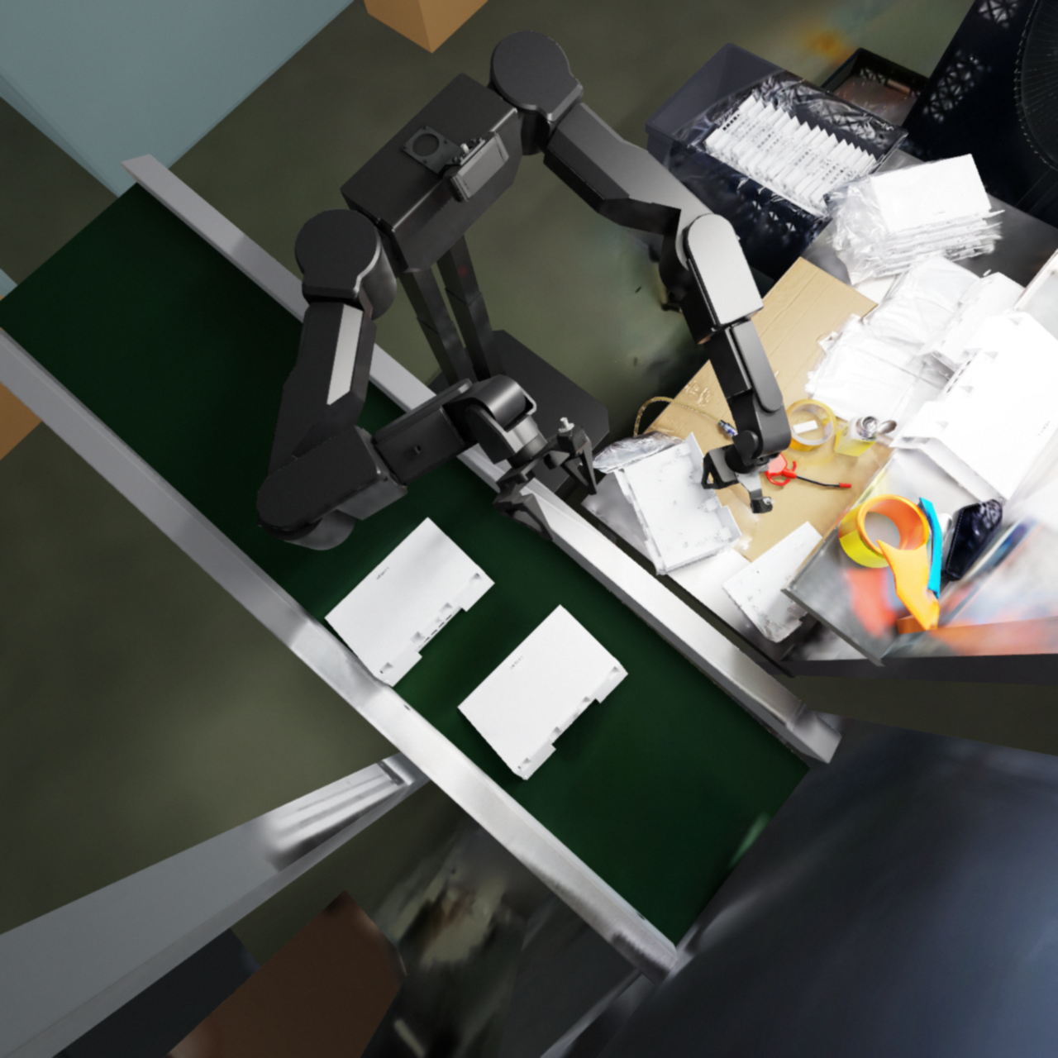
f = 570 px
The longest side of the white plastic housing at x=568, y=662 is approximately 22.7 centimetres.
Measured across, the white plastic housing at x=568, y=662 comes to 13.9 centimetres.
